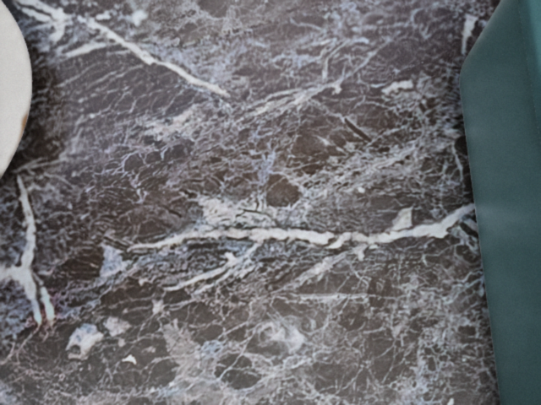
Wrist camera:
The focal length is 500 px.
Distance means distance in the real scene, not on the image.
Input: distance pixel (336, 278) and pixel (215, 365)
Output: roughly 0.067 meters
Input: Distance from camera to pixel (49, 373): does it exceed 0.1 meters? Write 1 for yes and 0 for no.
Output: 1
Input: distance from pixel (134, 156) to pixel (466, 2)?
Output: roughly 0.188 meters
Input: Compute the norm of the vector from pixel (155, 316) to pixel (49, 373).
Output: roughly 0.051 meters
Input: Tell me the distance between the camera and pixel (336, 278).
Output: roughly 0.231 meters
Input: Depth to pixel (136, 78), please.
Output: roughly 0.249 meters
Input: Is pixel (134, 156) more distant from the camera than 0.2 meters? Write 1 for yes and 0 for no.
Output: 1
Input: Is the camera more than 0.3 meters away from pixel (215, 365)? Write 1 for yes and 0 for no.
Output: 0
